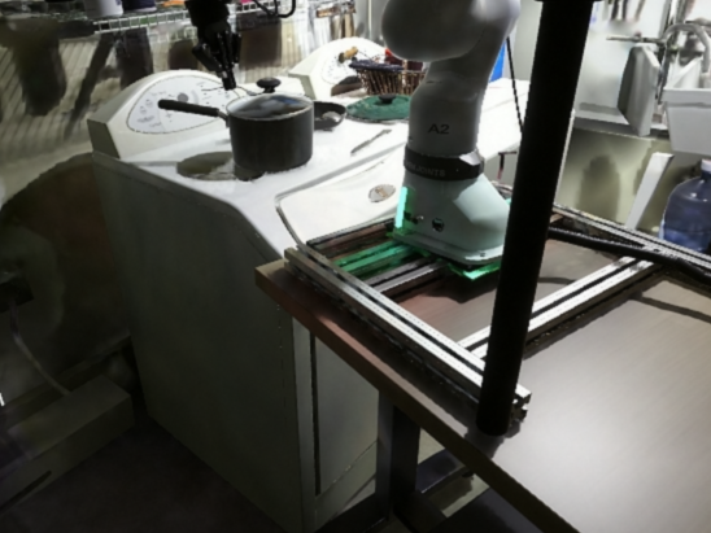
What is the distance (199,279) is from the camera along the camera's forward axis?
4.024 feet

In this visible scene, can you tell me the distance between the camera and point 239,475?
1.491m

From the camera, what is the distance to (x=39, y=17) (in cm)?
125.9

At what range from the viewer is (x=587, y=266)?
0.950m

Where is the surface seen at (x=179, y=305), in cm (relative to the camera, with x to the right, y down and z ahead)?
(-43.5, 9.6, 133.4)

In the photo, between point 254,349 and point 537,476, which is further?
point 254,349

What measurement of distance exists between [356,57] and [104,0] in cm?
92.0

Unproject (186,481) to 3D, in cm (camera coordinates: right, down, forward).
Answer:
(-49.0, 62.1, 157.6)

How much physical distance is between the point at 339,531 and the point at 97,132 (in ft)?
3.648

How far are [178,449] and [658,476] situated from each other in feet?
4.669

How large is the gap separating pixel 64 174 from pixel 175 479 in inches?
36.73

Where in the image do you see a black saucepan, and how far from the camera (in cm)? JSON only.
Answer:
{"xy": [253, 135], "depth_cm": 113.1}

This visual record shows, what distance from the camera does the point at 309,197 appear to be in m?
1.135

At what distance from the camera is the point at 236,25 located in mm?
1844

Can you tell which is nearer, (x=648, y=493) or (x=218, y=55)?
(x=648, y=493)

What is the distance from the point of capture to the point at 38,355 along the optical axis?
1600mm

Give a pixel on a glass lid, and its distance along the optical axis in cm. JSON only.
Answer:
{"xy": [269, 105], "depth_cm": 113.0}

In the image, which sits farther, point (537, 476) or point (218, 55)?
point (218, 55)

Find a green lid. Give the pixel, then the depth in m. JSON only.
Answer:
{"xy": [397, 109], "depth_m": 1.534}

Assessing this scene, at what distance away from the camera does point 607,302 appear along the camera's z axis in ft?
2.762
